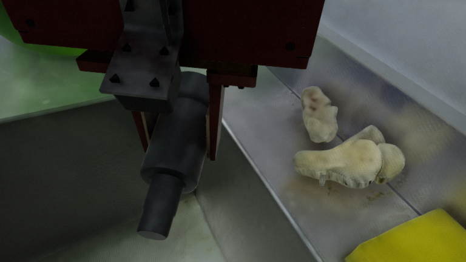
the cream food scrap located at [322, 116] width:
3.1 centimetres
the cream food scrap located at [322, 116] depth:
23.5 centimetres
